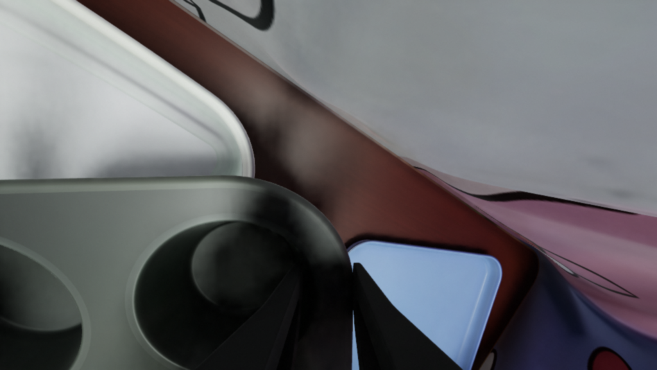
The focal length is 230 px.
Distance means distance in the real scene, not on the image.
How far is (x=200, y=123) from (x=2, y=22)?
135 mm

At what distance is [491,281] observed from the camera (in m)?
0.30

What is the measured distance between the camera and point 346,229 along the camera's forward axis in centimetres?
25.2

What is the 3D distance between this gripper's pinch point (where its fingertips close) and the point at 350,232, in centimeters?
15.1

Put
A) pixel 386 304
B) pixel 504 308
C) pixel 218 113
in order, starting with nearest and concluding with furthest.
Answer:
1. pixel 386 304
2. pixel 218 113
3. pixel 504 308

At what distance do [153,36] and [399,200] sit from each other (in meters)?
0.27

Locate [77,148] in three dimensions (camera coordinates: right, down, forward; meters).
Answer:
(-0.196, -0.028, 0.181)

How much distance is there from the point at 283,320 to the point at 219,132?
0.18 meters

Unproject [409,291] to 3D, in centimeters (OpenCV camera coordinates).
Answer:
(9.8, 13.1, 28.3)

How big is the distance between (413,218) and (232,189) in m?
0.23

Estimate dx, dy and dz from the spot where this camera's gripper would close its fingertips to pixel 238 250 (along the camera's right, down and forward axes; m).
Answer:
(-0.043, -0.009, 0.007)

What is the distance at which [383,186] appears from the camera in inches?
9.97

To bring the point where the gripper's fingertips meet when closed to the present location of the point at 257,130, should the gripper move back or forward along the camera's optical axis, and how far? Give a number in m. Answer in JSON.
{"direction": "forward", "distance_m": 0.107}

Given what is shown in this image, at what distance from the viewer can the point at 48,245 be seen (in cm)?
7.5

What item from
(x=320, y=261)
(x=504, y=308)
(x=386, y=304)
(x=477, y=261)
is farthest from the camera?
(x=504, y=308)

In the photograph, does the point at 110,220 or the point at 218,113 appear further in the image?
the point at 218,113

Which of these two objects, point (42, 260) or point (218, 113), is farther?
point (218, 113)

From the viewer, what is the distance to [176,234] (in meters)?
0.08

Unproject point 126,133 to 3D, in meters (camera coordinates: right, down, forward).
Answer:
(-0.164, -0.041, 0.187)

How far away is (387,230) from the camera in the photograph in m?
0.26

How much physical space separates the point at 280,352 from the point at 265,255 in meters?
0.06

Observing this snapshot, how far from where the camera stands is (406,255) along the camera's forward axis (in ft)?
0.89

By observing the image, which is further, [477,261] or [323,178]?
[477,261]

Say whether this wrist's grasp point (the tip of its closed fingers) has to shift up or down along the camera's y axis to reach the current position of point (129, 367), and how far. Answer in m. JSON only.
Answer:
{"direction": "down", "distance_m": 0.029}

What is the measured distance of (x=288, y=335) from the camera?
0.282 feet

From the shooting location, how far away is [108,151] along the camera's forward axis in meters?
0.19

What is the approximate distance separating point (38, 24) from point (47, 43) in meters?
0.01
